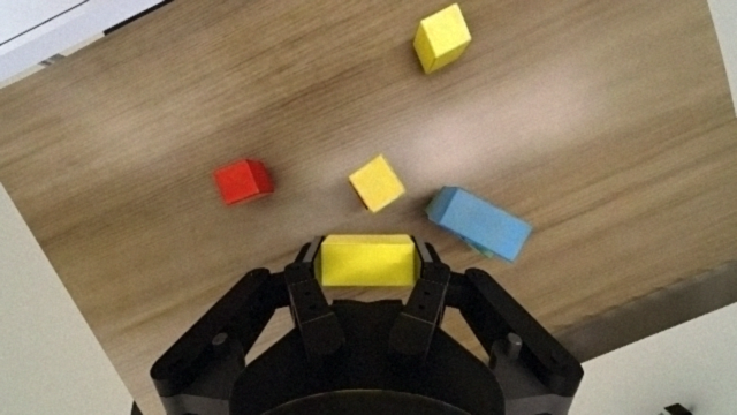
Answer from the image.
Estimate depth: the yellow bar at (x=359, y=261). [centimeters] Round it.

Approx. 15 cm

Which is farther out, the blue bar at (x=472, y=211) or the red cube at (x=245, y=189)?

The red cube

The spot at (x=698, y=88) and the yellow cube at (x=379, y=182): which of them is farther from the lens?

The spot at (x=698, y=88)

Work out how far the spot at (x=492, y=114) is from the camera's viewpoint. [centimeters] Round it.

Approx. 21 cm

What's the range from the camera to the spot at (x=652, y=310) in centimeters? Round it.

Approx. 23 cm

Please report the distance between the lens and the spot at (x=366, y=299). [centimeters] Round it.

Approx. 23 cm

